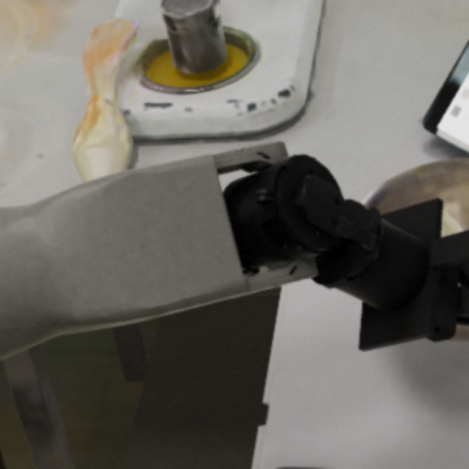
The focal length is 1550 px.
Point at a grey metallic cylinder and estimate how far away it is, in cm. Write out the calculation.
Pixel: (186, 57)
Edges: (170, 50), (225, 41)
Size in pixels = sqrt((225 - 170)^2 + (50 - 41)^2) = 56 px
Physical size: about 5.7 cm
Distance = focal length * physical size / size in pixels = 1550 * 5.7 / 56 = 157.8 cm
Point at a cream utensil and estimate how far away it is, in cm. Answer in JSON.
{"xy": [108, 136], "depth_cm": 154.5}
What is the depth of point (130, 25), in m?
1.635
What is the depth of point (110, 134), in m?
1.546
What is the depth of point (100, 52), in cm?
161.2
